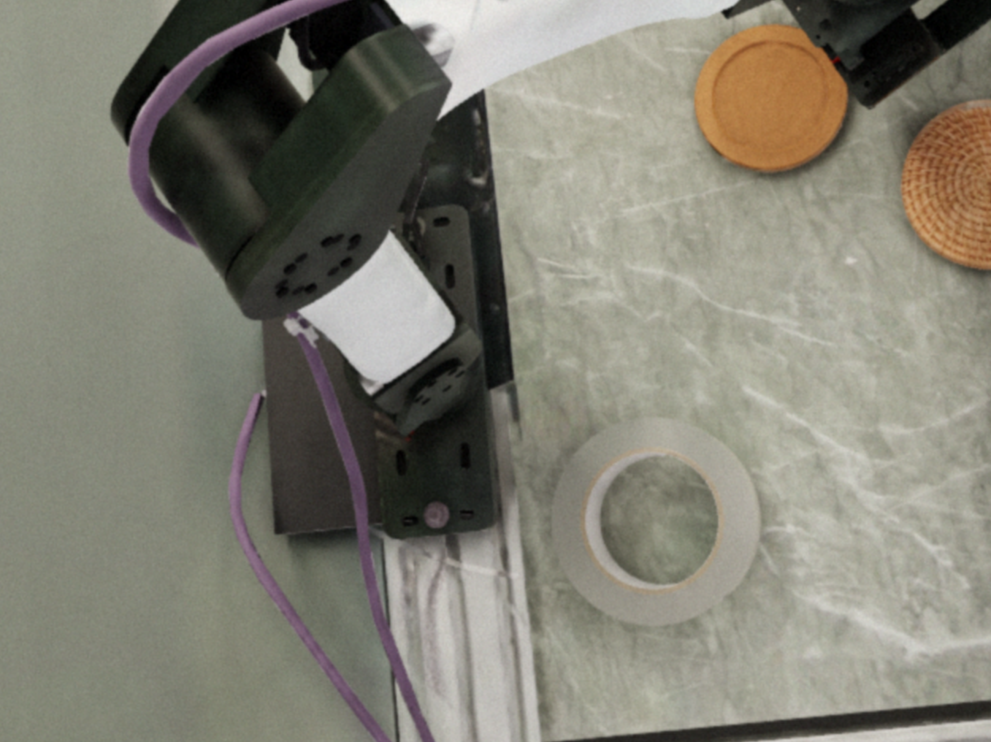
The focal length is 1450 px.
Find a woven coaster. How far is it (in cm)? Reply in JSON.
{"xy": [974, 213], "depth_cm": 85.2}
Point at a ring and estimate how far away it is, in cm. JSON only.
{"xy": [611, 581], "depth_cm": 81.9}
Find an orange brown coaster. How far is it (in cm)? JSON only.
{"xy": [752, 86], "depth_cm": 89.2}
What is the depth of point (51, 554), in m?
0.943
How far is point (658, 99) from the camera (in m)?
0.910
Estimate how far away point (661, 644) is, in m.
0.852
